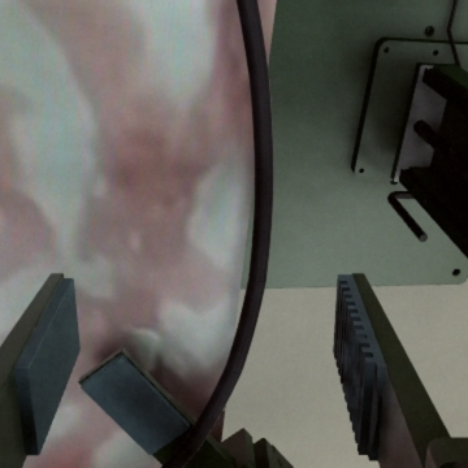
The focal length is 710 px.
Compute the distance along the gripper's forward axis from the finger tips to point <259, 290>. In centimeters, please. 8.4 centimeters.
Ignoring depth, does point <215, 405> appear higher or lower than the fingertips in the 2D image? Lower.
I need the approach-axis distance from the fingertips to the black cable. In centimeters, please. 8.7 centimeters.
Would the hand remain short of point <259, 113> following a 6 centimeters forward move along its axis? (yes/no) Yes.
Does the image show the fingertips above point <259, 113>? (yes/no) No.
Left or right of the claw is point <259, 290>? Right.
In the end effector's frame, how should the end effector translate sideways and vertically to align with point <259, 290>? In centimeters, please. Right 1.7 centimeters / down 3.4 centimeters.
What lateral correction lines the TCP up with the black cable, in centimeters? Right 2.0 centimeters.
